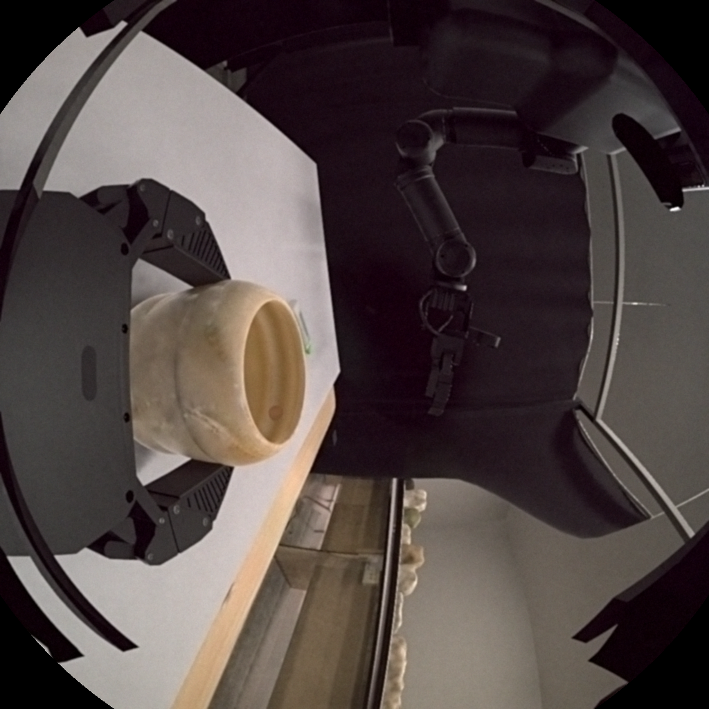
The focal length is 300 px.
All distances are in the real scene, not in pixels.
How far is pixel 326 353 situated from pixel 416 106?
1449mm

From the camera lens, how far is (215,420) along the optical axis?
0.115 metres

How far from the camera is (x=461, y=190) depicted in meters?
1.265

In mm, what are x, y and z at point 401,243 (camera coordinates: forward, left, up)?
(1407, -240, 561)

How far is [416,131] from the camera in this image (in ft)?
1.438

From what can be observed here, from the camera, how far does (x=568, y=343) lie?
4.520 feet

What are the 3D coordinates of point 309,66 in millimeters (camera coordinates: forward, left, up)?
(1114, 259, 1673)

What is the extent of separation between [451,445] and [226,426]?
66.05 inches

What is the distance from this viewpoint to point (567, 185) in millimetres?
1120

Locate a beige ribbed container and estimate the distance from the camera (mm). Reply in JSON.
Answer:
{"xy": [199, 370], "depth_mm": 111}

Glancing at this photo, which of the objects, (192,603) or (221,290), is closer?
(221,290)

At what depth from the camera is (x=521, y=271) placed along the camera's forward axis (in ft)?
4.371

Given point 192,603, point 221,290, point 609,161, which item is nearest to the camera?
point 221,290

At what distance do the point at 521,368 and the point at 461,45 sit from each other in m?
1.650

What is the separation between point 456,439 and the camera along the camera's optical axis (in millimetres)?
1632

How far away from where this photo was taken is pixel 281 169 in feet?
1.255

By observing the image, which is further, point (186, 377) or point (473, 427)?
point (473, 427)

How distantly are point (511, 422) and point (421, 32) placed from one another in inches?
72.37
